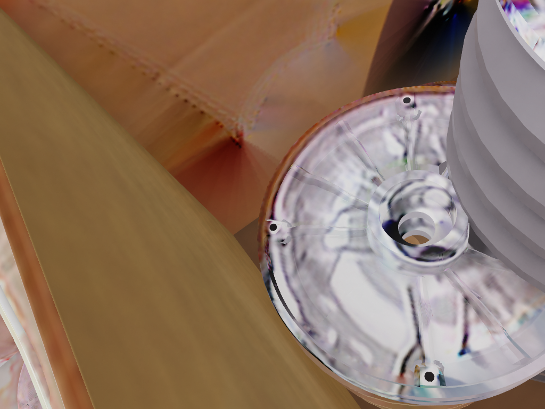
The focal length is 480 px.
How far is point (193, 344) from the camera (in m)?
0.119
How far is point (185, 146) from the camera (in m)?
0.331
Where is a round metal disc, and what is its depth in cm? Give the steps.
Position in the image: (360, 257)
Edge pixels: (328, 114), (452, 400)
Span in pixels = √((452 − 328)² + (400 − 114)²) = 312 px
True span ≈ 13.7 cm
Distance from the camera = focal length × true span ÷ span in pixels = 480 × 13.7 ÷ 312 = 21.1 cm
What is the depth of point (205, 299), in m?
0.154
